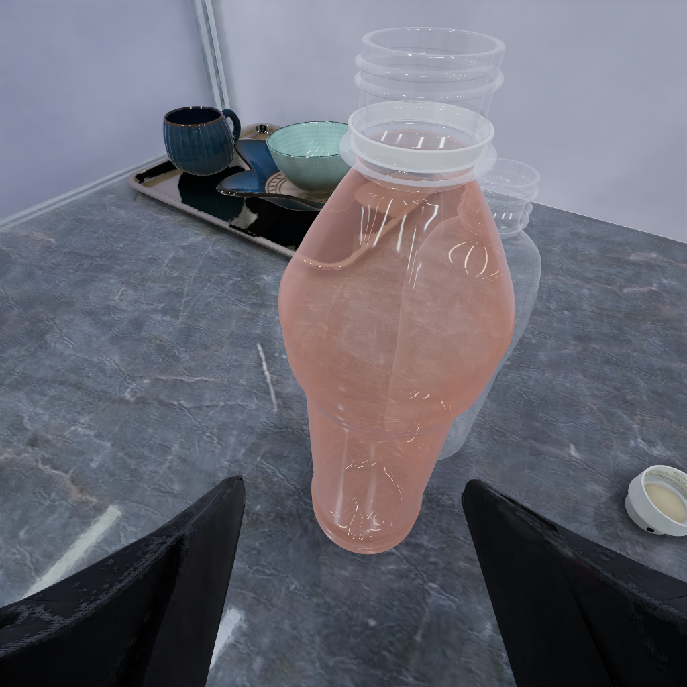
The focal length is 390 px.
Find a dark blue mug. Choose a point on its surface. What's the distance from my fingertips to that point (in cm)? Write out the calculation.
Where the fingertips would meet: pixel (357, 477), depth: about 12.1 cm
Dark blue mug: pixel (194, 145), depth: about 47.1 cm
Forward = object depth - fingertip depth = 47.1 - 12.1 = 35.0 cm
Right of the fingertips: about -18.6 cm
Down from the fingertips: about -28.1 cm
Distance = sqrt(forward^2 + right^2 + down^2) = sqrt(35.0^2 + (-18.6)^2 + (-28.1)^2) = 48.6 cm
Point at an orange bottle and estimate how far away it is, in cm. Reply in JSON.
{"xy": [431, 281], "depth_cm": 8.1}
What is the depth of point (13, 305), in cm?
34.3
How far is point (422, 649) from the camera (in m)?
0.18
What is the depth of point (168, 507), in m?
0.23
